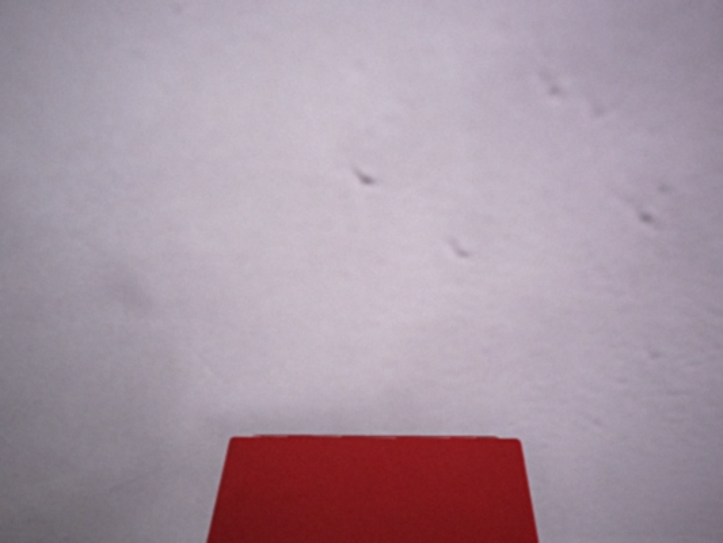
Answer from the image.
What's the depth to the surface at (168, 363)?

143 mm

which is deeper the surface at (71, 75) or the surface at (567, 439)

the surface at (567, 439)

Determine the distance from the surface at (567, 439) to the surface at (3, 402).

100 mm

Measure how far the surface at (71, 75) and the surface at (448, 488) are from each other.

72 mm

